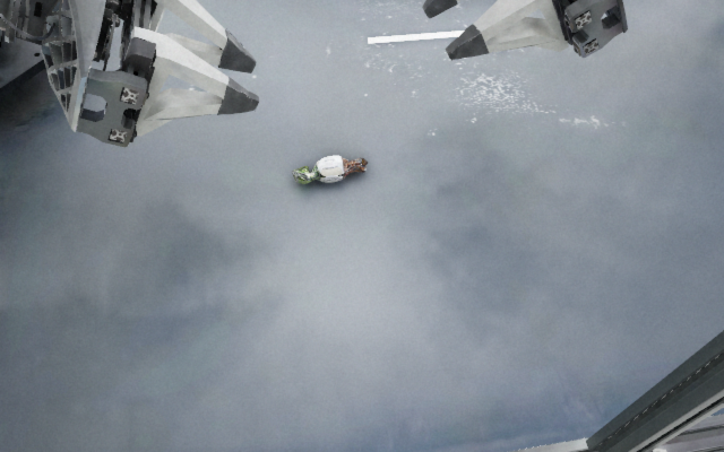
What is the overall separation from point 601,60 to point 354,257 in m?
0.344

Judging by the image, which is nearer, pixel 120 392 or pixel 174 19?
pixel 120 392

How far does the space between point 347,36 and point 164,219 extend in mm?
270

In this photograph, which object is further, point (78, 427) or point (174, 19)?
point (174, 19)

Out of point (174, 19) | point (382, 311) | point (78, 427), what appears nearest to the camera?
point (78, 427)

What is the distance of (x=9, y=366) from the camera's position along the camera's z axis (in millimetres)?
434

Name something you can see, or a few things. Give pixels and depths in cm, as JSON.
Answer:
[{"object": "candy", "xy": [328, 164], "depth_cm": 52.8}]

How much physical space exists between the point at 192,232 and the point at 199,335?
0.292ft

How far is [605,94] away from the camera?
2.013 ft

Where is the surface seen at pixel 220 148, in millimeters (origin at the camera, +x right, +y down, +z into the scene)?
(-123, -67, 550)

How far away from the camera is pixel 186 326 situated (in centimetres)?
45.7

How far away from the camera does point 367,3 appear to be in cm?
67.0

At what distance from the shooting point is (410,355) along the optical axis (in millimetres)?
454

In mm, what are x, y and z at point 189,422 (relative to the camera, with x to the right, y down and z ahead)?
(-114, 130, 420)

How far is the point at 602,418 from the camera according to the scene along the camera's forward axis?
436 mm

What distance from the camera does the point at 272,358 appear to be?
1.467 feet

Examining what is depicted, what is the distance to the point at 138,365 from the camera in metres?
0.439

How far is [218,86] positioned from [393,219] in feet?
0.602
